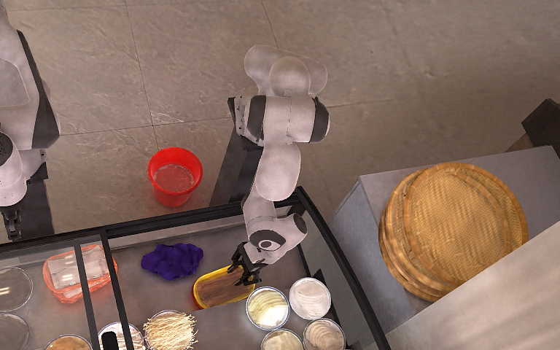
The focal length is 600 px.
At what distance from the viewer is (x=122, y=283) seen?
1.945 meters

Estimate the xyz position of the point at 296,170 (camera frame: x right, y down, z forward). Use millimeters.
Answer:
(42, -10, 1535)

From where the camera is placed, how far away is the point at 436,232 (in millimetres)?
1987

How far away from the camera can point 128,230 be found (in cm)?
185.9

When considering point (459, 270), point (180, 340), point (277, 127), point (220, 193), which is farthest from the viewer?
point (220, 193)

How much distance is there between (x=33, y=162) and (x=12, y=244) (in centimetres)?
24.9

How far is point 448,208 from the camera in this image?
6.663ft

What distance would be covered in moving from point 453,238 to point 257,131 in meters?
0.852

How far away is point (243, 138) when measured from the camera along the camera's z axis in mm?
2066

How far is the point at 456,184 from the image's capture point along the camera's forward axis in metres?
2.073

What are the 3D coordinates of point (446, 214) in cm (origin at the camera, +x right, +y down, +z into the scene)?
(55.8, 13.3, 202.1)

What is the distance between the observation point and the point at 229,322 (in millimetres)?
1864

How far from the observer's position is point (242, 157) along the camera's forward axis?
7.023 feet

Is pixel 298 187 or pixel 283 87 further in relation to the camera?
pixel 298 187

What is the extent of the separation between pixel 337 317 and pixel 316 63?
80.2 centimetres

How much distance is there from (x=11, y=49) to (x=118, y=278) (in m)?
0.911

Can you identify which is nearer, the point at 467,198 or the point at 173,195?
the point at 467,198
